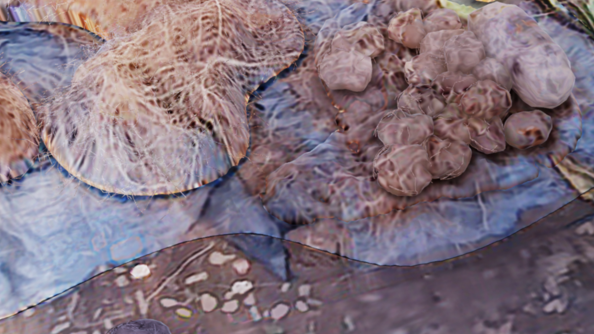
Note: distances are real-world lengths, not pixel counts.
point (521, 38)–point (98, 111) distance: 307 millimeters
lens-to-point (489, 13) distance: 804 millimeters
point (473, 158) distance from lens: 763 millimeters
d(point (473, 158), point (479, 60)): 74 millimeters
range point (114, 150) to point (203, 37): 105 millimeters
